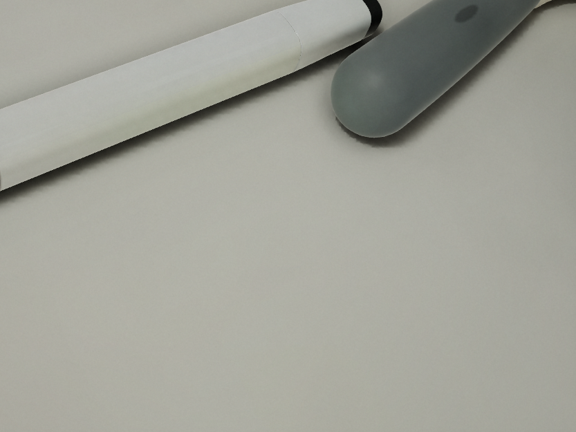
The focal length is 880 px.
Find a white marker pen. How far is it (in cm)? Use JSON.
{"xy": [267, 39], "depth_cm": 22.4}
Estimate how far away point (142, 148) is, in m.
0.22
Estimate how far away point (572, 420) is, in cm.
20.7
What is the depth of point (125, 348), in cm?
19.2
